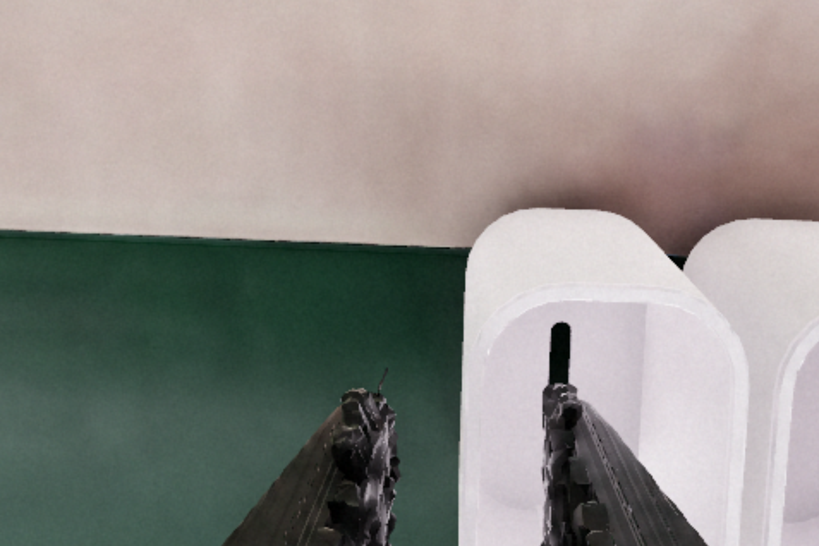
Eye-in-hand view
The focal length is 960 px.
Measured against the claw, the spot at column 256, row 33 lies left.
Measured against the claw, the spot at column 759, row 186 lies right.
Measured against the claw, the spot at column 145, row 366 lies left.
Measured along the approach axis, the fingertips are short of the spot at column 759, row 186 by 1.6 in.
Measured from the camera, the spot at column 256, row 33 is 5.1 in away.
Depth-wise, along the approach, the spot at column 145, row 366 lies in front of the fingers by 1.2 in.
